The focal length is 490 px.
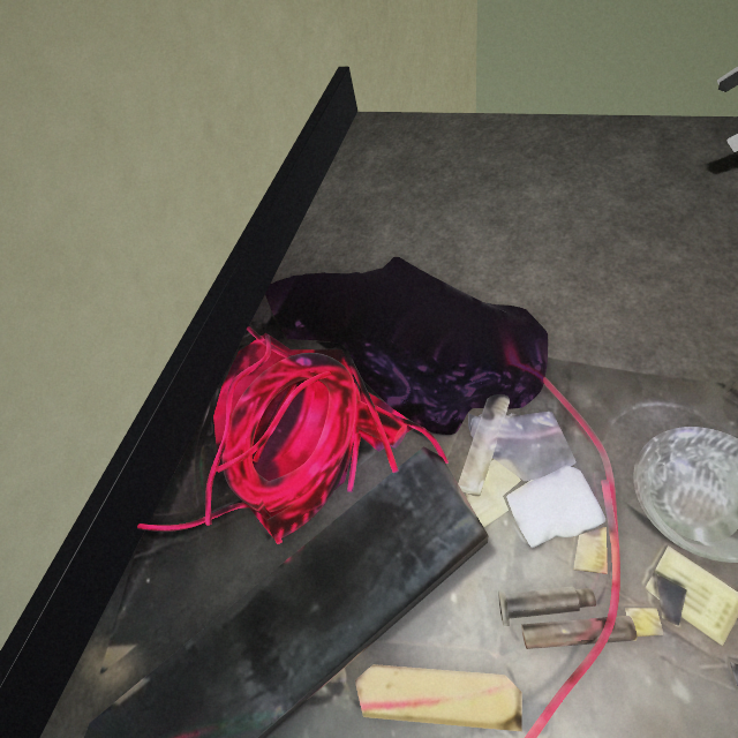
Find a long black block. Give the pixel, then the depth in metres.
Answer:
(275, 656), 0.317 metres

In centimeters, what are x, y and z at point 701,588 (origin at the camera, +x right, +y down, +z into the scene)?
(21.4, 14.1, 31.5)

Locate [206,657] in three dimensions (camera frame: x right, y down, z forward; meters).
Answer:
(-0.107, 0.191, 0.324)

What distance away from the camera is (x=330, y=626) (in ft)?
1.053

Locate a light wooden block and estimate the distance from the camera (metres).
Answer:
[489, 693], 0.294 metres

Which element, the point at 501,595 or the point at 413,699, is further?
the point at 501,595

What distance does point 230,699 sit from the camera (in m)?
0.309

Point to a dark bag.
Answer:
[406, 355]

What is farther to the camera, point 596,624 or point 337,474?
point 337,474

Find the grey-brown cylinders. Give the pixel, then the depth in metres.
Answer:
(554, 637), 0.306 metres

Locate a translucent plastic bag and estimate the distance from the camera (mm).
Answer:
[535,446], 375 mm

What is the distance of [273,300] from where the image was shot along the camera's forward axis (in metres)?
0.511

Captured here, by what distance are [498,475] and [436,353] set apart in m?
0.106

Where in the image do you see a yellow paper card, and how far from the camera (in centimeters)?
(715, 603), 31.0 centimeters

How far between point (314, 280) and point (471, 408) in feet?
0.719

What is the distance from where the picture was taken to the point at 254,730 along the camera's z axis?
29.8cm

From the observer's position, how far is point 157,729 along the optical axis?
0.308 meters

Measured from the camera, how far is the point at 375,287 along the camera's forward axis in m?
0.477

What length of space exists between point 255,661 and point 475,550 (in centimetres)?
16.3

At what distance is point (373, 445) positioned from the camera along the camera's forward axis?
0.405 m

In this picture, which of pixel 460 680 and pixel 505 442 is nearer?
pixel 460 680

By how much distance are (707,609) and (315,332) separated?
367 millimetres

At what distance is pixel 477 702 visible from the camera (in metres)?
0.292
